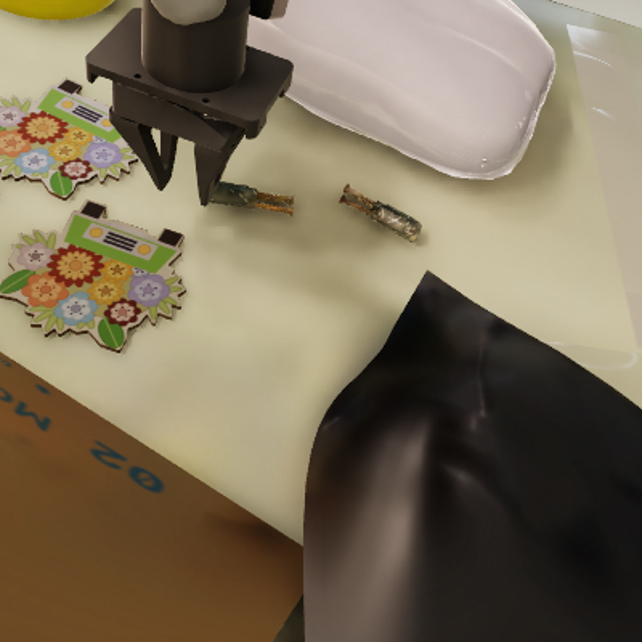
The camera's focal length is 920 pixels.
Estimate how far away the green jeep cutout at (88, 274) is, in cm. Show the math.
Actual span ≈ 11.0 cm
Edge pixels: (12, 251), (181, 303)
Span in the image = √((181 - 12)² + (303 - 251)²) = 177 px
Depth = focal length · actual span / span in the image = 920 · 11.0 / 177 = 57.2 cm
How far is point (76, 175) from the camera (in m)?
0.63
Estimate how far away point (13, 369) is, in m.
0.49
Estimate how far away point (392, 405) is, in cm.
50.7
